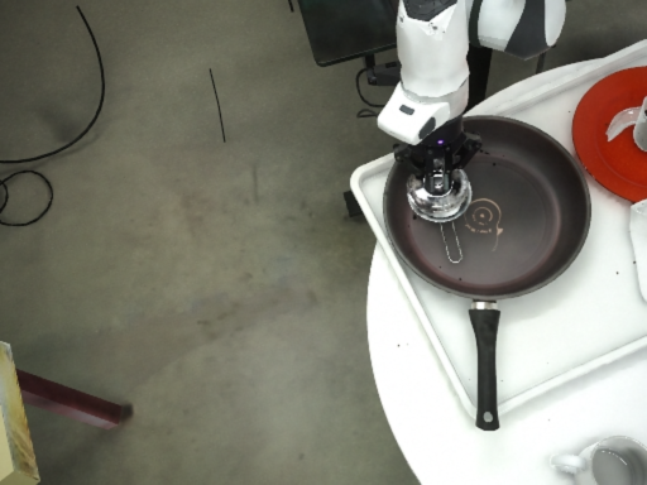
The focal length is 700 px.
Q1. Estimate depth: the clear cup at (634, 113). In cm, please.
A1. approx. 106 cm

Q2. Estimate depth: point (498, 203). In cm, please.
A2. approx. 112 cm

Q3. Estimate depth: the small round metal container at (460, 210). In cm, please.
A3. approx. 109 cm

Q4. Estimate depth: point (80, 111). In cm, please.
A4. approx. 219 cm

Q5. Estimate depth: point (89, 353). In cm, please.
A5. approx. 188 cm

